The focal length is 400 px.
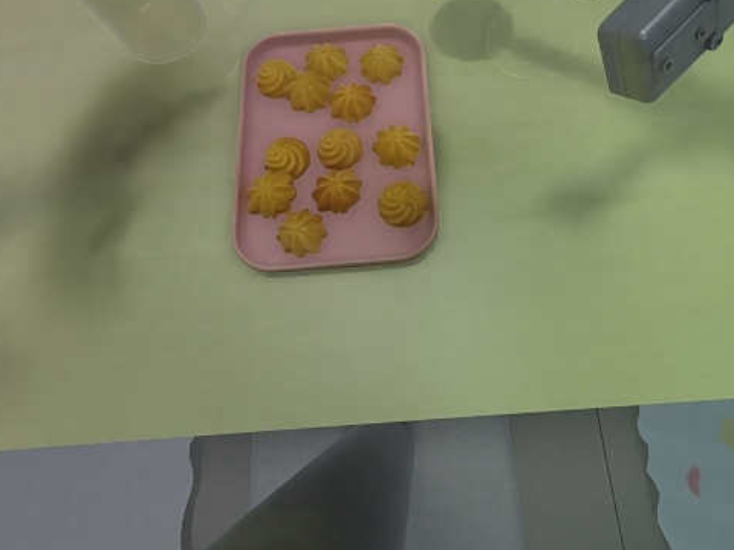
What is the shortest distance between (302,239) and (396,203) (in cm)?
8.1

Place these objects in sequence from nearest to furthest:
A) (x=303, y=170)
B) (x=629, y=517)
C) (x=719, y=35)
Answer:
(x=719, y=35), (x=303, y=170), (x=629, y=517)

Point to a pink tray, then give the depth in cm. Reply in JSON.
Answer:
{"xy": [367, 242], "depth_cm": 33.6}

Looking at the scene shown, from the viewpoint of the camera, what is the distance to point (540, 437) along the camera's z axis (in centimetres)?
95.1

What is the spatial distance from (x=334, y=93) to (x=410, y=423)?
23.67 inches

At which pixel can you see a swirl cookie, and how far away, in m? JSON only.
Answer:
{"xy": [268, 72], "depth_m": 0.369}

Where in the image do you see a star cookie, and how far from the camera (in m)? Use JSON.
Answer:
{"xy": [335, 185], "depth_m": 0.335}

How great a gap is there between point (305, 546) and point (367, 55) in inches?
14.61

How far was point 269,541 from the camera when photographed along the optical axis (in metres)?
0.218

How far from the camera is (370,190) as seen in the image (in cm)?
34.6

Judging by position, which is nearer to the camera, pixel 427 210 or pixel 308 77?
pixel 427 210

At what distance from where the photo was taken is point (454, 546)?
2.317 ft

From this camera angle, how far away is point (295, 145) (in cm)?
35.6

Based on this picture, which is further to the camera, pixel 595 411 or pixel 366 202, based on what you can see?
pixel 595 411

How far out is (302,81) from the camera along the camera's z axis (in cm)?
36.0

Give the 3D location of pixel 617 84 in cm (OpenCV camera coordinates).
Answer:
(12.7, -9.7, 18.7)

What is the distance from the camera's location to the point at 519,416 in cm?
96.8

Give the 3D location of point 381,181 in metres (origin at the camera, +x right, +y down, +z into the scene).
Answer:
(0.013, -0.083, 0.347)

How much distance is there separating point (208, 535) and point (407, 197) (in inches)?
40.58

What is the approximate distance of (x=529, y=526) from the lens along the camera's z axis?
0.917 meters
